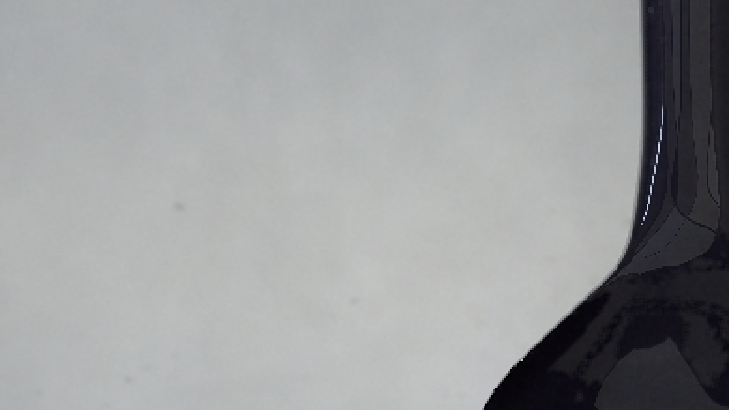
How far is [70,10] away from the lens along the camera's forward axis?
10.52 inches

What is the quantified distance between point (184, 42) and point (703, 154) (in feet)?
0.421

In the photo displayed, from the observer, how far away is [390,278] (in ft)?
0.957

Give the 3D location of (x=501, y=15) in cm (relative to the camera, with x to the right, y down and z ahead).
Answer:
(2.3, -3.1, 26.9)

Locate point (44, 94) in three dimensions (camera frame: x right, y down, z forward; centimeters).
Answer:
(-5.4, -1.8, 27.4)

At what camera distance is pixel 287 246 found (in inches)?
11.35

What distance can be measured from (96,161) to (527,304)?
0.267 feet

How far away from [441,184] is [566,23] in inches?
1.43

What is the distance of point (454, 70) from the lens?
27.3 cm

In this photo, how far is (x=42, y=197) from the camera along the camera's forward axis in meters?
0.283

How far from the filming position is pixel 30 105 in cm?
27.5

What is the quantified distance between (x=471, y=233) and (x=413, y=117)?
0.025 meters

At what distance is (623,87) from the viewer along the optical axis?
0.275 m

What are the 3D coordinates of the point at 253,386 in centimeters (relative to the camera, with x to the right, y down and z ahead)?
(-2.1, 3.4, 30.2)

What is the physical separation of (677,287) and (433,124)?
0.118 m

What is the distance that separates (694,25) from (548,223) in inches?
5.05

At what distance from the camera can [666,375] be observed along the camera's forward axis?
16.8 cm

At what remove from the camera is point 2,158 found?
27.9cm
